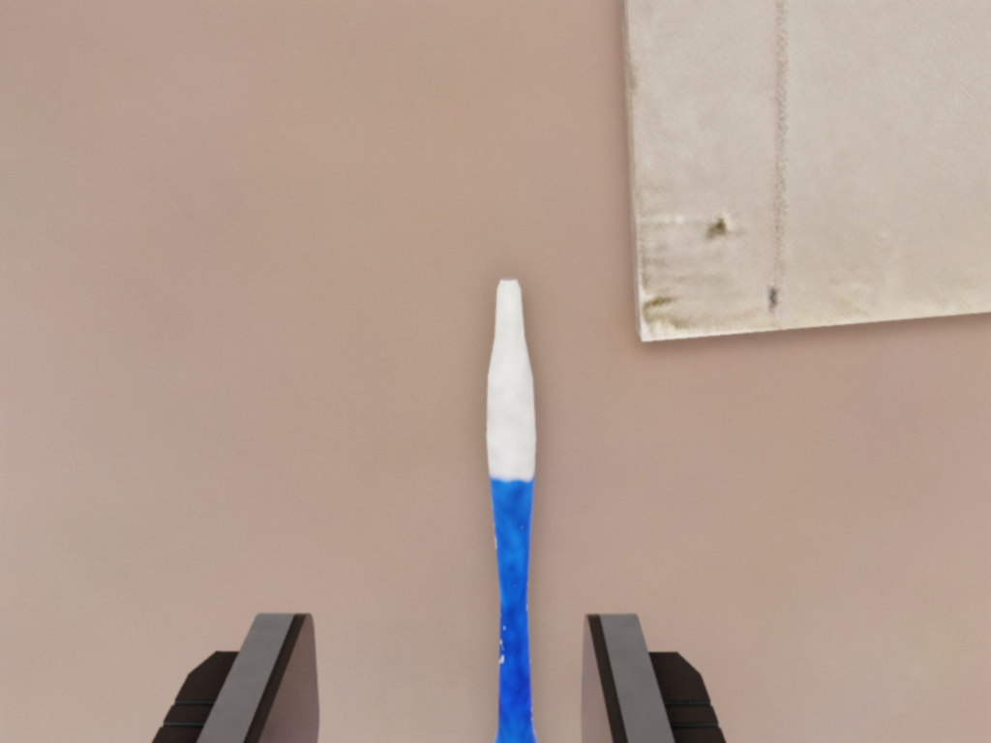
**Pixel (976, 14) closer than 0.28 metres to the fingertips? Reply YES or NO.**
YES.

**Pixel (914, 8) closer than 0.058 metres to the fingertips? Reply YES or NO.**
NO.

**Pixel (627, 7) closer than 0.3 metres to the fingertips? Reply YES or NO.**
YES.

